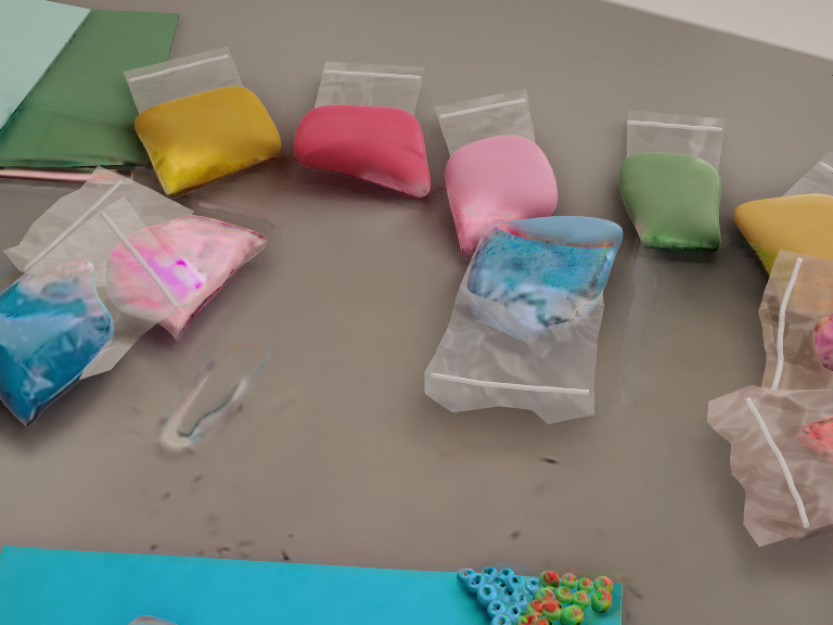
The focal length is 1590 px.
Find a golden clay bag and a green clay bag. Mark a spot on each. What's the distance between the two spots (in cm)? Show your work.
Golden clay bag: at (191, 127), depth ≈ 65.8 cm
Green clay bag: at (689, 154), depth ≈ 65.2 cm
Difference in the image plane ≈ 20.5 cm
Depth difference = 65.8 − 65.2 = 0.6 cm
Total distance = √(difference in the image plane² + depth difference²) = √(20.5² + 0.6²) = 20.5 cm
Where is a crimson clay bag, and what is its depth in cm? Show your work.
Location: (376, 109)
Opposite edges: (298, 125), (421, 132)
Size in the image = √((421 − 298)² + (132 − 125)²) = 123 px
Actual size ≈ 5.1 cm
Distance = focal length × actual size / size in the image = 1590 × 5.1 / 123 = 65.9 cm
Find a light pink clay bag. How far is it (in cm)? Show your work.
Location: (500, 157)
Opposite edges: (445, 183), (547, 159)
Size in the image = √((547 − 445)² + (183 − 159)²) = 105 px
Actual size ≈ 4.2 cm
Distance = focal length × actual size / size in the image = 1590 × 4.2 / 105 = 63.6 cm
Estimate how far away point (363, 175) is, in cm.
65.0
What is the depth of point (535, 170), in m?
0.637
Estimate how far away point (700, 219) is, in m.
0.620
